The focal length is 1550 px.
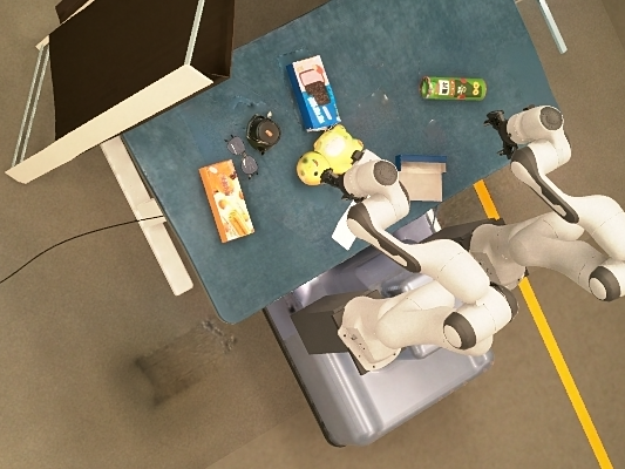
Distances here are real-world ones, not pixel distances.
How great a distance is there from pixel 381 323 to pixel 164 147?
0.810 metres

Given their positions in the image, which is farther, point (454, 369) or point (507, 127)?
point (454, 369)

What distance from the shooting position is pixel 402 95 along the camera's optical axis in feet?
15.761

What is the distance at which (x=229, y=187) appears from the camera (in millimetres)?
4485

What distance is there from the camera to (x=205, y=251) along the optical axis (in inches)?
176.78

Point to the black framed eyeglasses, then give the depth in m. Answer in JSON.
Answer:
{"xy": [235, 142], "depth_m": 4.544}

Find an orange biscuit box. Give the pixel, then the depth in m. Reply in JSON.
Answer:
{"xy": [231, 195], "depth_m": 4.485}

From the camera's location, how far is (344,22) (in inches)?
186.84

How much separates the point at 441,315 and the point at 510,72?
3.620 ft

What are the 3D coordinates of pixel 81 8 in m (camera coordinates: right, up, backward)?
(-0.684, 0.668, -4.597)

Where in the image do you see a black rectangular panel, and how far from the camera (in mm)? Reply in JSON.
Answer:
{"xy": [154, 51], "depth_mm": 4049}

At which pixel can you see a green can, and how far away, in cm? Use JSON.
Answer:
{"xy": [456, 92], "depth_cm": 481.0}

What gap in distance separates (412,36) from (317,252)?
760mm

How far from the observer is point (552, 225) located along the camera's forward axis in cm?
452.2

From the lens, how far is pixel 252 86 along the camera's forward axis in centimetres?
460.1

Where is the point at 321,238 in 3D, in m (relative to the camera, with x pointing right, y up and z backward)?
(0.028, -0.012, -4.645)

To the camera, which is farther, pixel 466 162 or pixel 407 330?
pixel 466 162

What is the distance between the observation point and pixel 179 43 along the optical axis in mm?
3857

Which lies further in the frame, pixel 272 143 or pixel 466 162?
pixel 466 162

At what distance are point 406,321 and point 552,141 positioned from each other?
0.642 m

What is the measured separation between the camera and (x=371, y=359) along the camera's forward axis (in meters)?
4.622
